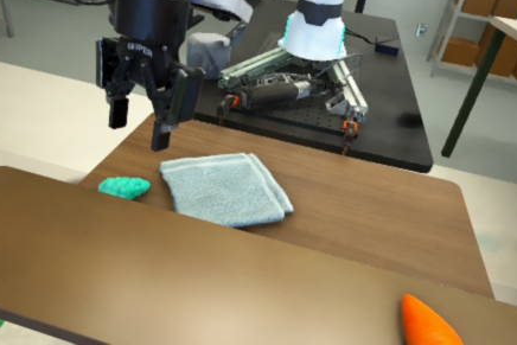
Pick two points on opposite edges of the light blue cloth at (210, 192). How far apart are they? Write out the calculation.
True size: about 17.4 cm
Edge pixels: (172, 196), (278, 186)
Size in pixels = sqrt((278 - 172)^2 + (196 - 186)^2) = 106 px
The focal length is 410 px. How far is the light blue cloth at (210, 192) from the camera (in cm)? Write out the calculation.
Distance from the camera = focal length * true size / size in pixels = 410 * 17.4 / 106 = 67.3 cm
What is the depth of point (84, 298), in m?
0.335
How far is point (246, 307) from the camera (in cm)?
34.6
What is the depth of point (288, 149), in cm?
80.1
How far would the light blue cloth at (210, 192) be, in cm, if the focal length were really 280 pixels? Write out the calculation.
Distance from the camera = focal length * true size / size in pixels = 280 * 17.4 / 106 = 46.0 cm
